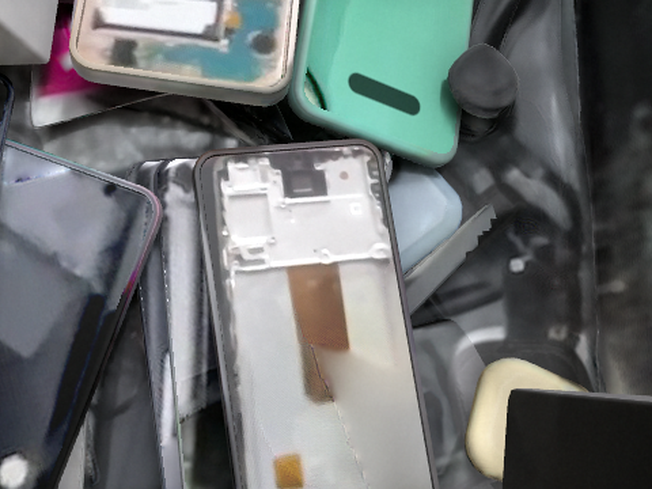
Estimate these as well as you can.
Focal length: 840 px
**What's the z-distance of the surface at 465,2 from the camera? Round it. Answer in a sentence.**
The surface at 465,2 has a depth from the camera of 38 centimetres.

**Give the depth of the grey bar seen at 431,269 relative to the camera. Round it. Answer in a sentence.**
The estimated depth of the grey bar seen at 431,269 from the camera is 36 centimetres.

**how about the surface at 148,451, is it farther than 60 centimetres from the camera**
no

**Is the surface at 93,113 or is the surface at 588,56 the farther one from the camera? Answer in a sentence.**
Between the surface at 588,56 and the surface at 93,113, the one that lies farther from the camera is the surface at 588,56.

